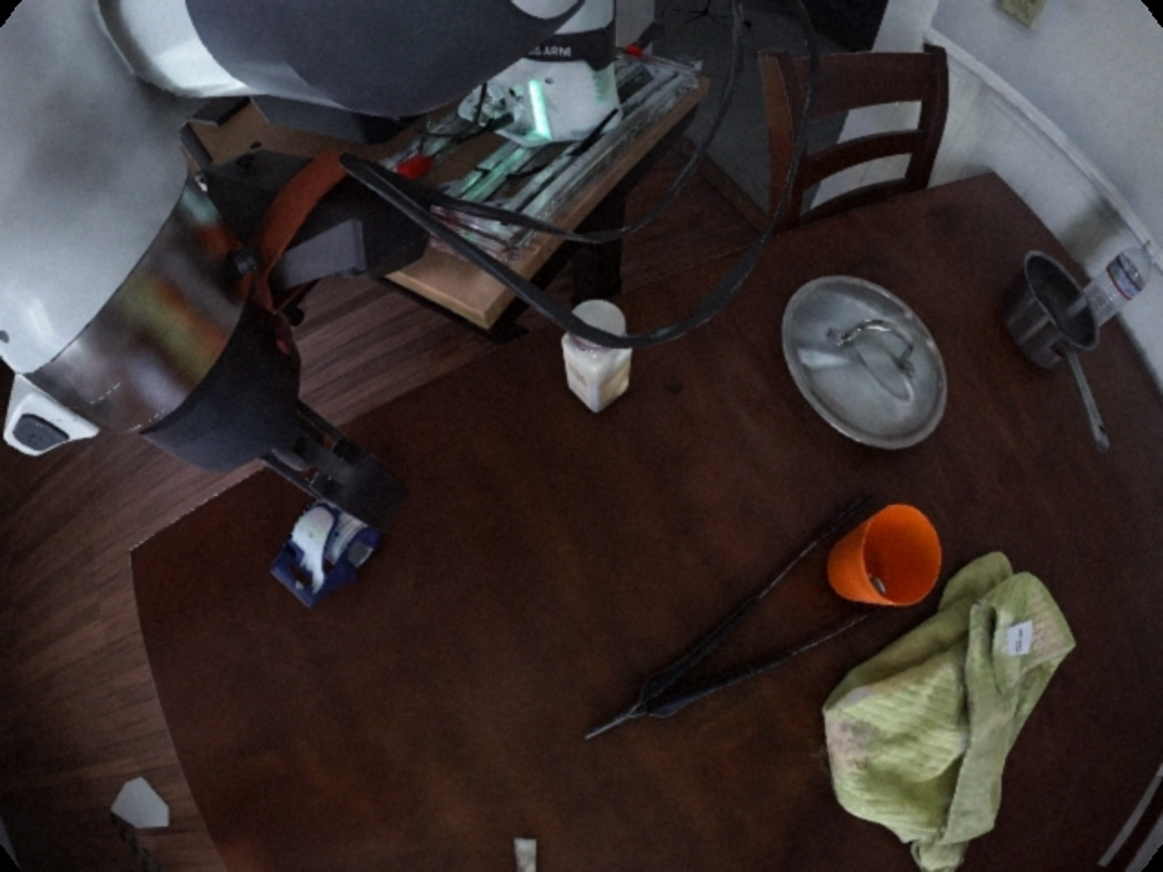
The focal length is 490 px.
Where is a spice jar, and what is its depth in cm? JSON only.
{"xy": [609, 371], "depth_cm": 38.4}
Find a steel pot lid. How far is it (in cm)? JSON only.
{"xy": [844, 364], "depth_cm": 40.7}
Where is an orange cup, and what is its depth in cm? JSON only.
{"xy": [891, 547], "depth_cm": 35.6}
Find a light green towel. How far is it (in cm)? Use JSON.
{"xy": [976, 678], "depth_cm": 28.7}
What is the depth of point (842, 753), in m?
0.294
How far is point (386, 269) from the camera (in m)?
0.450
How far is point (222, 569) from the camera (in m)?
0.394
